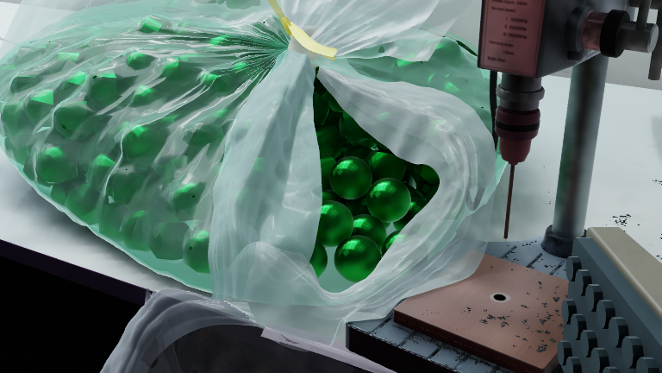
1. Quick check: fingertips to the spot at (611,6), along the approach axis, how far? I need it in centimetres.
39.6 cm
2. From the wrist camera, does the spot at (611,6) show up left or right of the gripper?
right
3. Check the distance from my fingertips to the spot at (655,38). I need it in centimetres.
39.5 cm
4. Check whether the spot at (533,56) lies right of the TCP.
yes
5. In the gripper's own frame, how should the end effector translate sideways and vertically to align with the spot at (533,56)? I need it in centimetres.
12.5 cm right; 2.5 cm down
